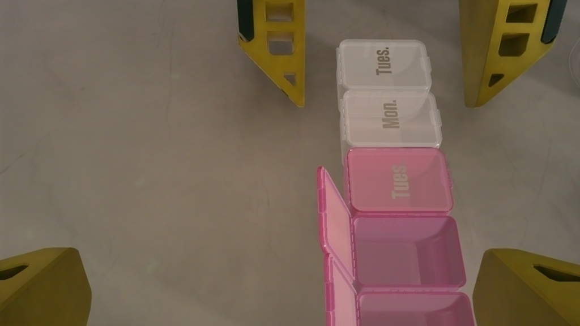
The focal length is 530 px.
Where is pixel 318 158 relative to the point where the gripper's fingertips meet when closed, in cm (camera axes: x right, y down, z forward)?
(1.4, -2.0, 14.0)

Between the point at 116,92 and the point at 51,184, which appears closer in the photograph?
the point at 51,184

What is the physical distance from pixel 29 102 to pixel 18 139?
0.068ft

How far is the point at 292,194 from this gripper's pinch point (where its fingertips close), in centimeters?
13.0

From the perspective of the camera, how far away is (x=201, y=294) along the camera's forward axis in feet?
0.655

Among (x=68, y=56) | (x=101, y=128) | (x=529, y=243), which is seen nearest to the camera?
(x=529, y=243)

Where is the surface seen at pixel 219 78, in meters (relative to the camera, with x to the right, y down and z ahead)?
(-0.034, -0.041, 0.254)

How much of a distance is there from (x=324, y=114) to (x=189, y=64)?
0.071m

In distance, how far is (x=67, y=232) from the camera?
0.212m

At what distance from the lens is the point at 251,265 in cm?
20.6

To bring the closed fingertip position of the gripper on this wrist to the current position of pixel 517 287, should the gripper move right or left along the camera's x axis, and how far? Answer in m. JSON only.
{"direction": "right", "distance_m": 0.035}

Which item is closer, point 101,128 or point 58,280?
point 58,280

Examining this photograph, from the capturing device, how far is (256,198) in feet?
0.725

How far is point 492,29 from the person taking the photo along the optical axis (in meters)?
0.201

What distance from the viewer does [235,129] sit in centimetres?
23.9

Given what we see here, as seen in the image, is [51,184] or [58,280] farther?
[51,184]

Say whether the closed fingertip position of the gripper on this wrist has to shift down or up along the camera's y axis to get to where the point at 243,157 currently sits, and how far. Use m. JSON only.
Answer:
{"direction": "up", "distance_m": 0.021}

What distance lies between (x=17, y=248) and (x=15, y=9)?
13.8cm

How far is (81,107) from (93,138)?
2.0cm

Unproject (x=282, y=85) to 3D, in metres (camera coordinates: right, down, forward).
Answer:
(-0.003, -0.031, 0.211)

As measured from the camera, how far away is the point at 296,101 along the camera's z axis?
214 mm

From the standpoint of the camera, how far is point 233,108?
24.5cm

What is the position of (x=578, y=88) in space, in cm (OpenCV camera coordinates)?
(13.9, -3.6, 25.4)

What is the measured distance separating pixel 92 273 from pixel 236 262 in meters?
0.056

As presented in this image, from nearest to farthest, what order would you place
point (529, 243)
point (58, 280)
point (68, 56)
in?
point (58, 280) < point (529, 243) < point (68, 56)

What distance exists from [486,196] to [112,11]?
20.7 centimetres

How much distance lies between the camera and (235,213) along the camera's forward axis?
21.8 centimetres
